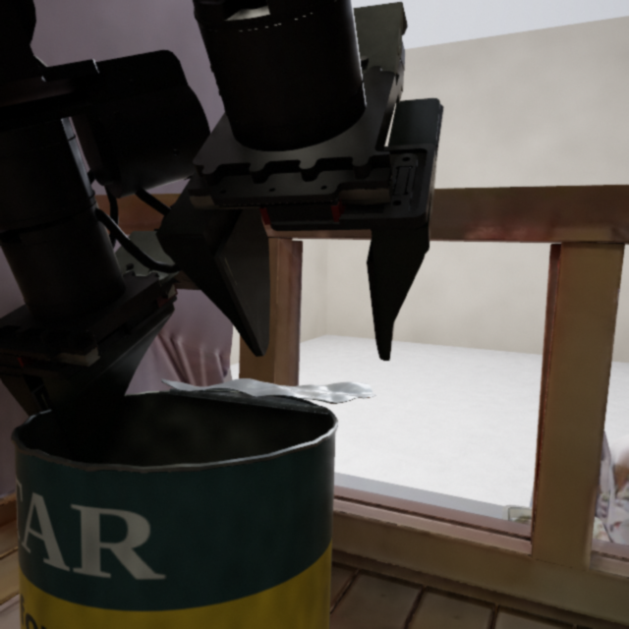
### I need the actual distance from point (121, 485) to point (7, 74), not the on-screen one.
0.199 meters

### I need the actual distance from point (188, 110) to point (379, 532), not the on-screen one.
0.510 meters

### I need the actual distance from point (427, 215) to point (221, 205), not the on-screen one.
0.081 meters

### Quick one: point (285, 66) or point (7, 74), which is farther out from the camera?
point (7, 74)

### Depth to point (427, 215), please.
0.205 meters

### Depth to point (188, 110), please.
0.326 meters

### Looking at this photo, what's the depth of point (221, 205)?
0.226 meters

